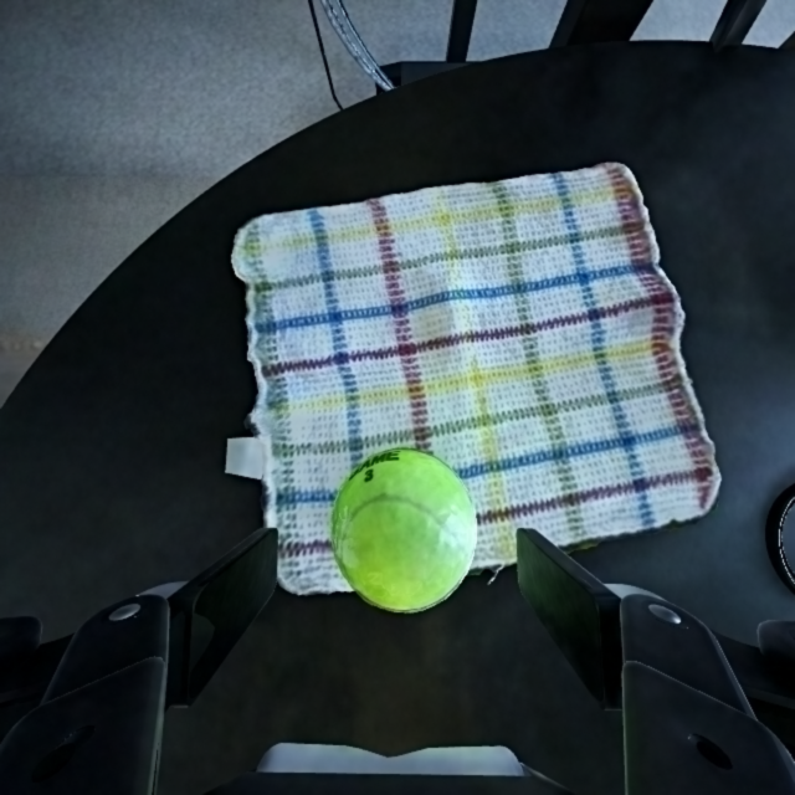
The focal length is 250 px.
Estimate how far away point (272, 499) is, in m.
0.152
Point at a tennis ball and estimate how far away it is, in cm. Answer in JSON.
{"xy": [427, 526], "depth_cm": 9.0}
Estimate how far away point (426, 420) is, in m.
0.159
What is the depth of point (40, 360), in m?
0.167
